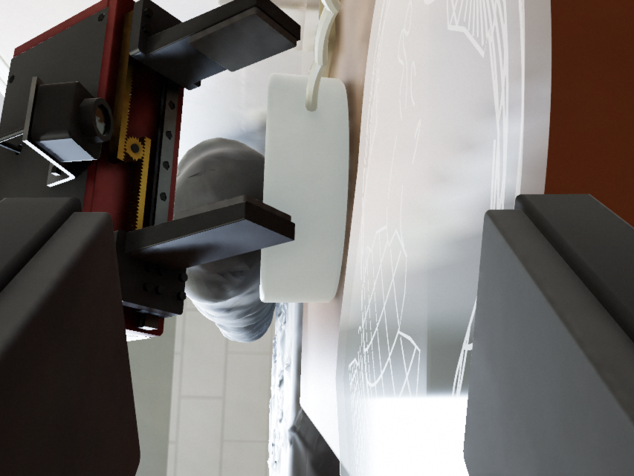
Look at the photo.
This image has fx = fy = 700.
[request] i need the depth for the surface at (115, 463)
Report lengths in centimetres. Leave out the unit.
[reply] 6.1
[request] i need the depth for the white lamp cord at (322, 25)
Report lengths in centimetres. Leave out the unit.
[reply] 22.9
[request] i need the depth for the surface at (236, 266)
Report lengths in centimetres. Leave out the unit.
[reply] 83.6
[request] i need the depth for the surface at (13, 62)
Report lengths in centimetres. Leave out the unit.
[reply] 35.6
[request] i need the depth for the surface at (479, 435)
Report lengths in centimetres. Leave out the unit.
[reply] 6.3
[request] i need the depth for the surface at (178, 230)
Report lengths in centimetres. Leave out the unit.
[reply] 25.9
